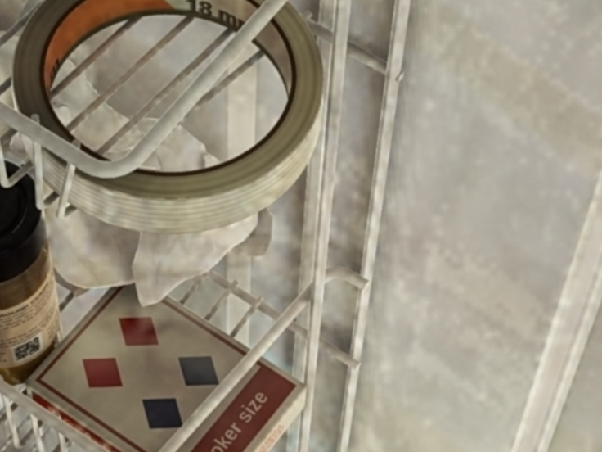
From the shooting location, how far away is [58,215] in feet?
1.754

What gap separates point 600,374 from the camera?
66.3cm

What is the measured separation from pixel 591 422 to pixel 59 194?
0.251 m

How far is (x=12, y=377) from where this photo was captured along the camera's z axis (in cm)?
71.4

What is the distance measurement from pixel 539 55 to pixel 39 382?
0.265 meters

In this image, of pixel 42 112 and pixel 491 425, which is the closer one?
pixel 42 112

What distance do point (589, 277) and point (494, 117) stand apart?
7.5 centimetres

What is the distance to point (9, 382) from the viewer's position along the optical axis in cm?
71.7

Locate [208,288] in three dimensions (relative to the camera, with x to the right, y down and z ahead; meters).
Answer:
(-0.041, 0.028, 0.797)

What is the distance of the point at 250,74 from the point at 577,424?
18.7cm

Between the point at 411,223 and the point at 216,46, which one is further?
the point at 411,223

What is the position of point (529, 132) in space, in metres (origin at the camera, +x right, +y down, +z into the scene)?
(0.071, -0.029, 0.567)

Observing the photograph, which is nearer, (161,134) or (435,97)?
(161,134)

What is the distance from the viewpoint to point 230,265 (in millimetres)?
769

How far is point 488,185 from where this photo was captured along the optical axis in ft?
1.975

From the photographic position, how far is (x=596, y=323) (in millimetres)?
640

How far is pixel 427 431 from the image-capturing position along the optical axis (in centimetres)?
76.2
